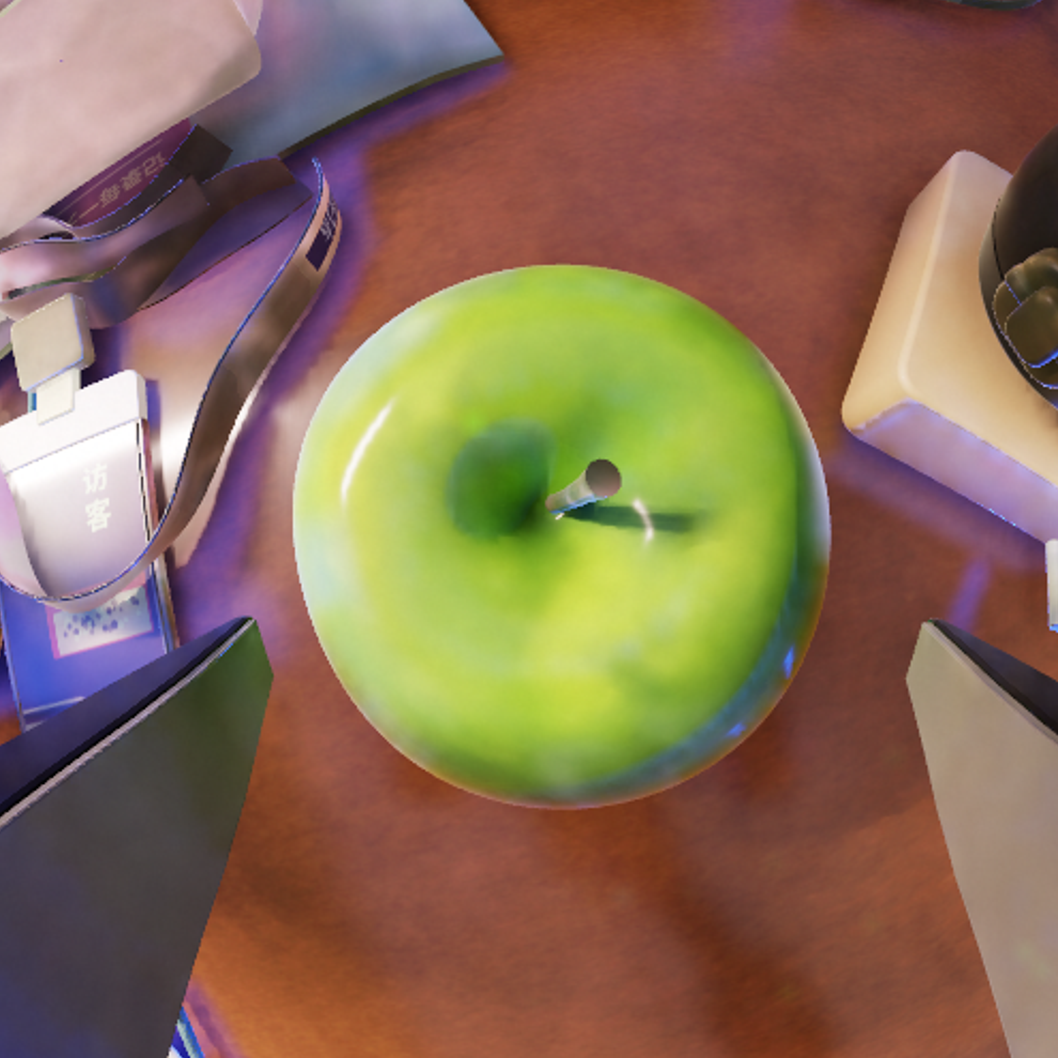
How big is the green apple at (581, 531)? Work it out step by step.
True size ≈ 6.6 cm
Edges: (306, 601), (822, 471)
Size in pixels = √((822 − 306)² + (601 − 471)²) = 532 px
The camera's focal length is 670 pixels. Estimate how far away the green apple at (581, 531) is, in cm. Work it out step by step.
Depth = focal length × true size ÷ size in pixels = 670 × 6.6 ÷ 532 = 8.3 cm
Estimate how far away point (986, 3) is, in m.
0.158
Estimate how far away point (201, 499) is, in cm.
14.1
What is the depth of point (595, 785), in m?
0.076
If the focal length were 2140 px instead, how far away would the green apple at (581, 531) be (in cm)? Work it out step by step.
Depth = focal length × true size ÷ size in pixels = 2140 × 6.6 ÷ 532 = 26.5 cm
